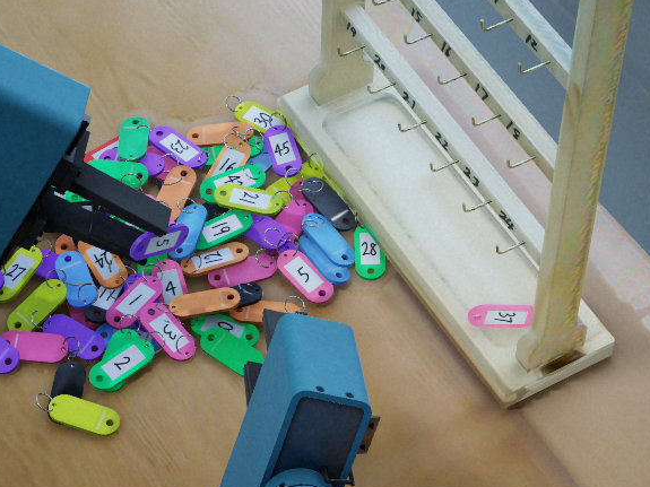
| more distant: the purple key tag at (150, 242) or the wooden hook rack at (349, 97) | wooden hook rack |
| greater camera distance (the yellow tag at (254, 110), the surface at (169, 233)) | yellow tag at (254, 110) |
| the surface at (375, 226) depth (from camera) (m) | 1.64 |
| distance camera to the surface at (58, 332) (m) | 1.61 |
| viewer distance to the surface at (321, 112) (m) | 1.70 |
